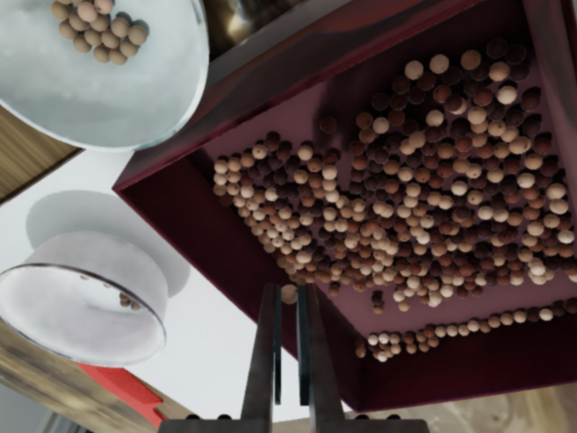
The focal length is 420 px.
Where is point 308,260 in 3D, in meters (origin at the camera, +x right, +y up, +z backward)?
(0.013, -0.029, -0.275)

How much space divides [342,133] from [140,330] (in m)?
0.221

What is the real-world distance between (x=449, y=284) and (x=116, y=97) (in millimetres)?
229

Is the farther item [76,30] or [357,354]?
[357,354]

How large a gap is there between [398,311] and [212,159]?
7.04 inches

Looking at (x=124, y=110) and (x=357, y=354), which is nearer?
(x=124, y=110)

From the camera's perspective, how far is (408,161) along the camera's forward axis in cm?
21.7

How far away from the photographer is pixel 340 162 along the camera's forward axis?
230 mm

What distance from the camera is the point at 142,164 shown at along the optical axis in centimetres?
18.6

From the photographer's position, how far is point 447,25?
0.177m

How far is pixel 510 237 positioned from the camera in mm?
236

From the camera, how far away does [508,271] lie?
273 millimetres

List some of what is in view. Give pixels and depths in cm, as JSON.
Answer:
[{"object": "white bowl", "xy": [44, 307], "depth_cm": 30.9}]

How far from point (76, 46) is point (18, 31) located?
0.025 metres

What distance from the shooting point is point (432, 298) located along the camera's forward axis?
0.278m

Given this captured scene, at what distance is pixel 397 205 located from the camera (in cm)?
24.6

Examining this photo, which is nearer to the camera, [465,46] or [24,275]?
[465,46]

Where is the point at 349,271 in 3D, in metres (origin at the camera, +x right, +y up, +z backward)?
(0.041, -0.037, -0.278)
